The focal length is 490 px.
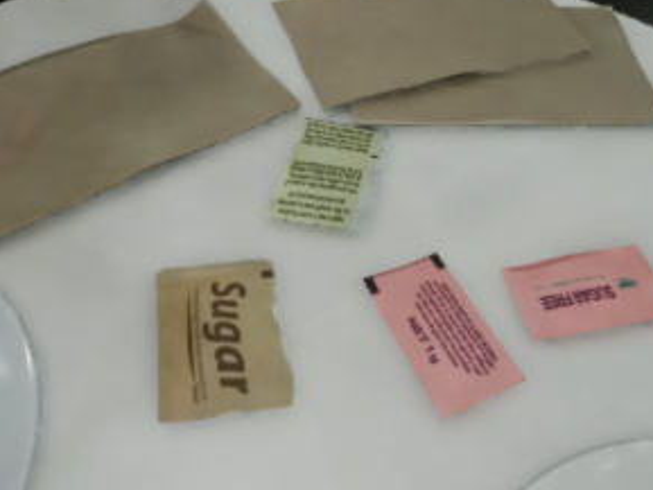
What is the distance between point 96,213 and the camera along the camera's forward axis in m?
0.23

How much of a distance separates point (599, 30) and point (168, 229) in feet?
0.92

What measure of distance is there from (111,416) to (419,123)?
0.20 metres

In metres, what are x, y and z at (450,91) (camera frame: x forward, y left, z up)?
(0.274, -0.067, 0.082)

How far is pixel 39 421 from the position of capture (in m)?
0.17

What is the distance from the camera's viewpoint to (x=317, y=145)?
0.25 meters

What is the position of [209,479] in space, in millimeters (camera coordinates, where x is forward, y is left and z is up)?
(161, 39, -79)

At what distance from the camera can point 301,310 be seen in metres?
0.20

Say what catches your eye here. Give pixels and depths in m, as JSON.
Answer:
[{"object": "green sweetener packet", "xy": [328, 150], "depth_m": 0.247}, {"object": "brown napkin", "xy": [44, 168], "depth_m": 0.238}, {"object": "overlapping brown napkins", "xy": [367, 39], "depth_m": 0.296}, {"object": "brown sugar packet", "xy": [238, 364], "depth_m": 0.178}, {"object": "pink sweetener packet", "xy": [608, 294], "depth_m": 0.199}]

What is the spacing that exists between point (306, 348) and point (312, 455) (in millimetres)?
39

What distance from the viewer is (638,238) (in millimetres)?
221

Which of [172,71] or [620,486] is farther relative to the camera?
[172,71]

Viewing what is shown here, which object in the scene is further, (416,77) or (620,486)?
(416,77)

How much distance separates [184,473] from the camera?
16.2 centimetres

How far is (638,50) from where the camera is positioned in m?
0.30

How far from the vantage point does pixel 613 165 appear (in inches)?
9.71

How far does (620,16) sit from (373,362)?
28.5 centimetres
